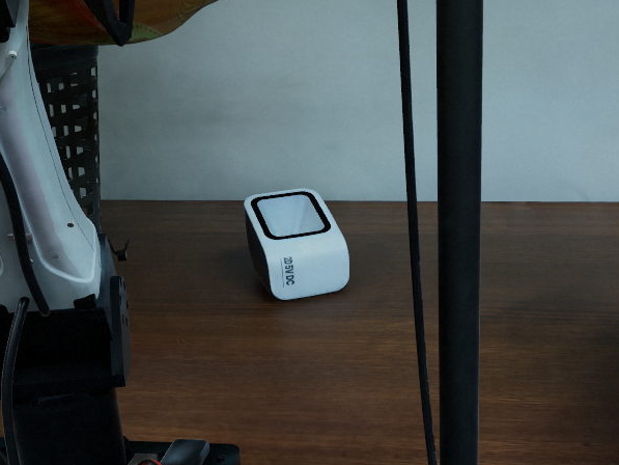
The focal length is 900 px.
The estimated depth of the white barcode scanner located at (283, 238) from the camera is 3.2 ft.
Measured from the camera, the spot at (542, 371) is 2.5 ft away.
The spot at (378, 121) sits 4.2 ft from the camera.
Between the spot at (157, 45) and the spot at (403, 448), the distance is 2.7 ft.
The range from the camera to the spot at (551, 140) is 4.0 ft.
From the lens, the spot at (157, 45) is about 4.3 ft away.
